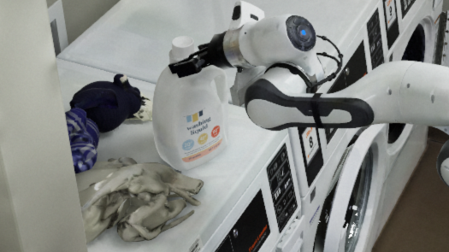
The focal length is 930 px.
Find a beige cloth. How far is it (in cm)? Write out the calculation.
Position in the image: (99, 204)
Edge pixels: (139, 164), (141, 240)
Size in the image = √((141 - 139)² + (240 - 164)²) = 76 px
Real size ≈ 15.5 cm
Distance = focal length · real size / size in the image = 930 · 15.5 / 76 = 189.7 cm
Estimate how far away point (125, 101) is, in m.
2.134
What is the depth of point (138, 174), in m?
1.871
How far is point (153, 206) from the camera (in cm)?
186.6
